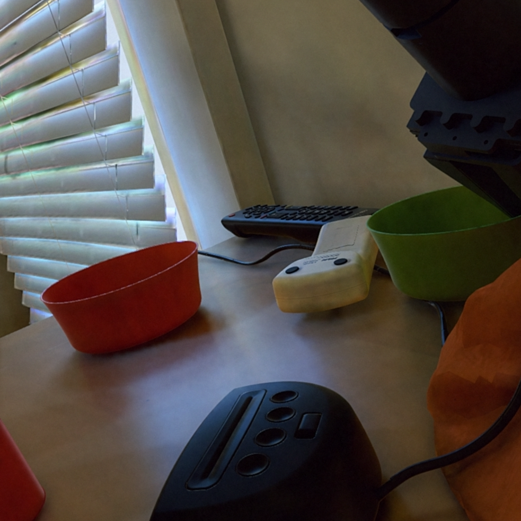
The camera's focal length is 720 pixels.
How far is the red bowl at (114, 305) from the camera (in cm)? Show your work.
Physical span ≈ 10.3 cm
Edge pixels: (58, 323), (198, 276)
Span in pixels = √((198 − 58)² + (323 − 276)²) = 148 px
Depth = focal length × physical span ÷ span in pixels = 720 × 10.3 ÷ 148 = 50.1 cm
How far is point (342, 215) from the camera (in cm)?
61.9
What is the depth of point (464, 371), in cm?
28.4
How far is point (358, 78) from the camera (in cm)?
68.3
